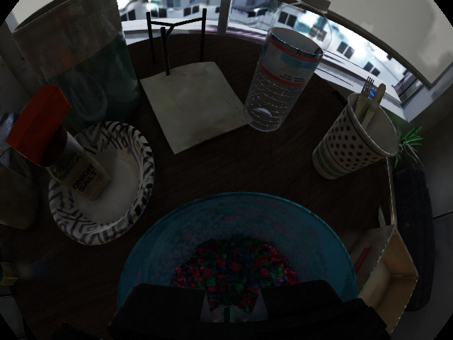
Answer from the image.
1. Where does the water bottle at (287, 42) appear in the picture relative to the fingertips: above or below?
above
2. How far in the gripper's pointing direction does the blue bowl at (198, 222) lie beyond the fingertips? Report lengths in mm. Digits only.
28
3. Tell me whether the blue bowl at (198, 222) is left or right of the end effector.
left
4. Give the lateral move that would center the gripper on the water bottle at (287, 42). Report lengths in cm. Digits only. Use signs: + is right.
5.6
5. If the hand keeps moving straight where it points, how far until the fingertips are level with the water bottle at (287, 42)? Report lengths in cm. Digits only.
4.6
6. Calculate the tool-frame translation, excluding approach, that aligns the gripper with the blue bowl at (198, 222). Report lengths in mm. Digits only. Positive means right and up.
(-21, 68)
